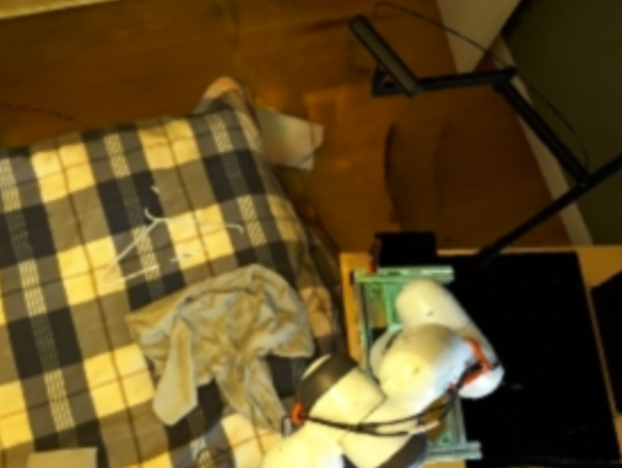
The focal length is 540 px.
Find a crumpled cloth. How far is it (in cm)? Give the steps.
Position in the image: (180, 335)
Opposite edges: (158, 382), (310, 334)
Apparent size = √((310 - 158)² + (382 - 334)²) = 159 px
True size ≈ 42.8 cm
Distance = focal length × true size / apparent size = 540 × 42.8 / 159 = 145.4 cm
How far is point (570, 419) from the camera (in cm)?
142.5
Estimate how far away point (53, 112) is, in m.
2.287
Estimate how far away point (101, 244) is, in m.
1.502
